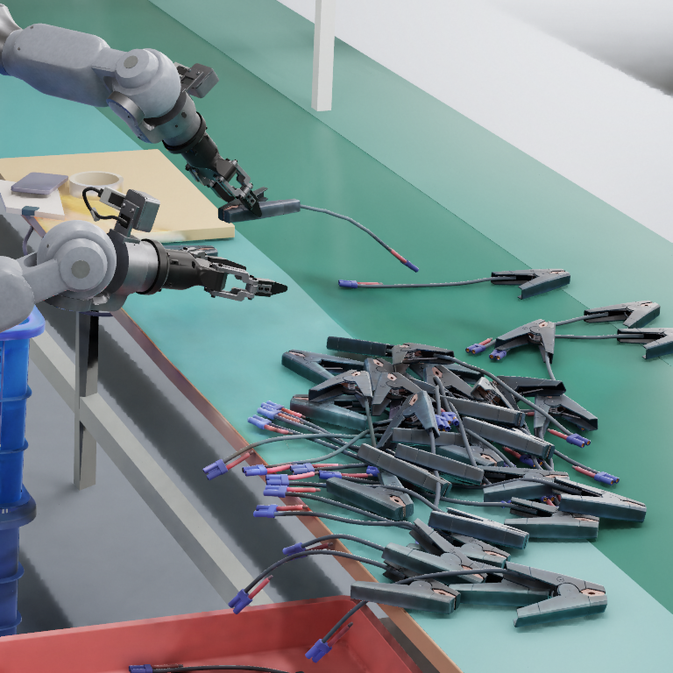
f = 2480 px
What's the depth to the dark grey clamp at (393, 389)? Measure in m. Digits only. Answer: 3.36
Please report the distance between the lens and the cable clamp at (509, 340). Measure in m. Digits only. Answer: 3.65
Please give distance of the dark grey clamp at (393, 389) from the cable clamp at (509, 340). Measure in m. Digits only. Answer: 0.35
Give me the range from the camera to the battery clamp at (534, 278). Measure in m. Digits only. Answer: 3.95
